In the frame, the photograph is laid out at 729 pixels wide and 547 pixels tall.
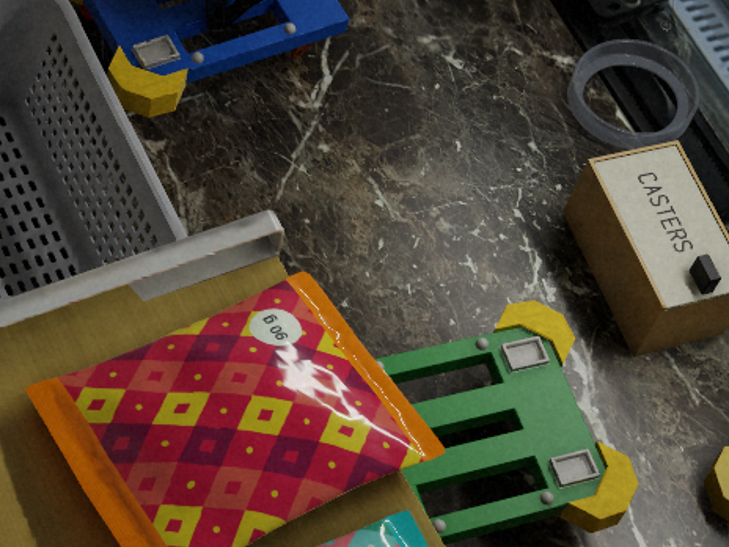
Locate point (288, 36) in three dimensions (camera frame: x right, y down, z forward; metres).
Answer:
(-0.056, -0.174, 1.378)

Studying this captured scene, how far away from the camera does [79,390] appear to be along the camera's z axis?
86.7 centimetres

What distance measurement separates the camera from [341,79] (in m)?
1.442

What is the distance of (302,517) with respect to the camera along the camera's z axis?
2.849ft

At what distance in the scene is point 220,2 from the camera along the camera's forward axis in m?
1.340

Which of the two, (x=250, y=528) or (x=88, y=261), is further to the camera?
(x=88, y=261)

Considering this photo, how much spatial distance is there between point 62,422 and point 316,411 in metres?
0.116

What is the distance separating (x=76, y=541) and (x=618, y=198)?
61.4 cm

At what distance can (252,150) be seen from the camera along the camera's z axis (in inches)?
54.76

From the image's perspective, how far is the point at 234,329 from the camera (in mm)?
895

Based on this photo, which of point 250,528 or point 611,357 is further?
point 611,357

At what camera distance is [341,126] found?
141.8cm

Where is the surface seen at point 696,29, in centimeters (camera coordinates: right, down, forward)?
(27.3, -20.1, 153.3)

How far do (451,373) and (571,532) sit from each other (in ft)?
0.459

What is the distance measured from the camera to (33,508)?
84.7 centimetres

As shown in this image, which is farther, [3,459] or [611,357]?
[611,357]

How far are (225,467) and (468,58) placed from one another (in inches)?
27.47
